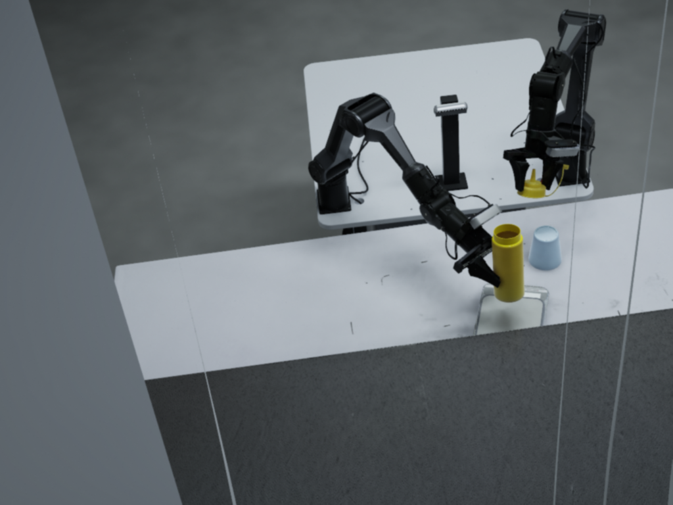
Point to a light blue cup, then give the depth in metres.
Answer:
[545,237], 2.618 metres

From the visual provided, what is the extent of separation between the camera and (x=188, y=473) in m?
2.205

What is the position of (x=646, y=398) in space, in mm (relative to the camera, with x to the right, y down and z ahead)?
(597, 281, 2240)

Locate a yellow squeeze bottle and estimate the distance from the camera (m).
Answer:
(513,273), 2.387 m

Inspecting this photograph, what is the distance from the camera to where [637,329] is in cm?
237.2

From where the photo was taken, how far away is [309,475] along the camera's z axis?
2177mm

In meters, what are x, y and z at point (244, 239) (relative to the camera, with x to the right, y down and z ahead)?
(-0.314, -0.046, 3.956)

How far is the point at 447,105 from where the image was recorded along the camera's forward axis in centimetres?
272.7

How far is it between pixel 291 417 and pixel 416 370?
0.271 m

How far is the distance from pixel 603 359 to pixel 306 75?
138.4 cm

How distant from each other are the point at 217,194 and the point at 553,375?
6.827 ft

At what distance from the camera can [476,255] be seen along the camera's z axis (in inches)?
96.17

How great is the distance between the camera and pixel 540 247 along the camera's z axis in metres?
2.621

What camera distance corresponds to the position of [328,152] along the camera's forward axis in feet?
9.022

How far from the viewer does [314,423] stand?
7.437 ft

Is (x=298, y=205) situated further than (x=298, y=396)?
Yes

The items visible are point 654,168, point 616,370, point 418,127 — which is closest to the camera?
point 616,370

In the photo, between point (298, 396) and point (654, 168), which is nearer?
point (298, 396)

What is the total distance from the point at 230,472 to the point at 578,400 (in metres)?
0.683
